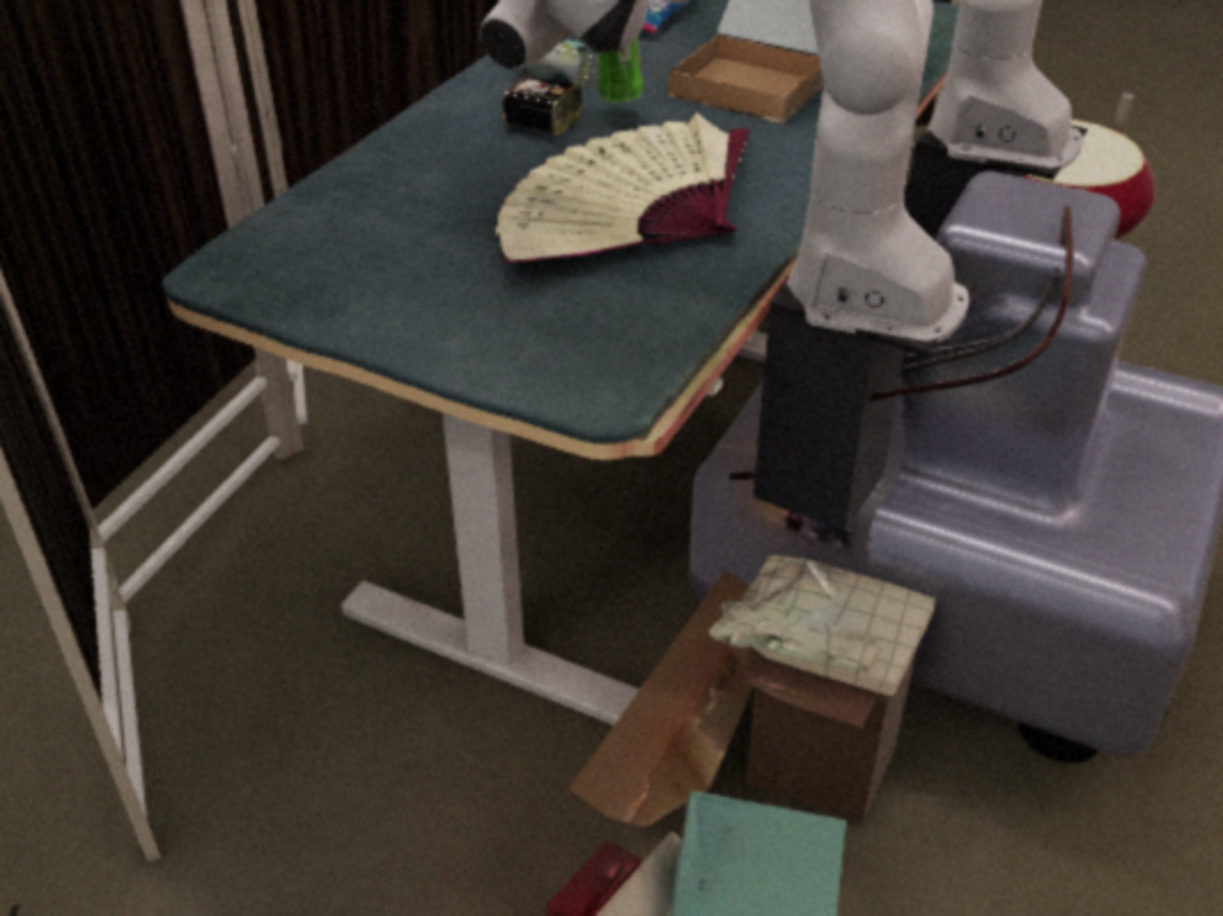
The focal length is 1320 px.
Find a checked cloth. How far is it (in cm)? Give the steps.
Pixel: (829, 634)
Endpoints: (746, 593), (915, 649)
Apparent span = sqrt((915 - 746)^2 + (649 - 593)^2) = 178 px
True span ≈ 24.3 cm
Distance from the camera = focal length * true span / apparent span = 1320 * 24.3 / 178 = 180.2 cm
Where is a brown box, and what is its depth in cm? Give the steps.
Pixel: (847, 756)
Endpoints: (750, 738), (896, 736)
Apparent span = sqrt((896 - 750)^2 + (738 - 736)^2) = 146 px
True span ≈ 21.4 cm
Distance from the camera = focal length * true span / apparent span = 1320 * 21.4 / 146 = 193.5 cm
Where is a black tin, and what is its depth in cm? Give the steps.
Pixel: (544, 102)
Endpoints: (502, 97), (580, 111)
Apparent span = sqrt((580 - 502)^2 + (111 - 97)^2) = 79 px
True span ≈ 12.8 cm
Distance from the camera = focal length * true span / apparent span = 1320 * 12.8 / 79 = 213.9 cm
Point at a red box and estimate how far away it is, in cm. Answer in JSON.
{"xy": [609, 866], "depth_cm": 170.5}
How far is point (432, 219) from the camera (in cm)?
182.4
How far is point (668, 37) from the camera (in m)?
2.290
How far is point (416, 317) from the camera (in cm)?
163.8
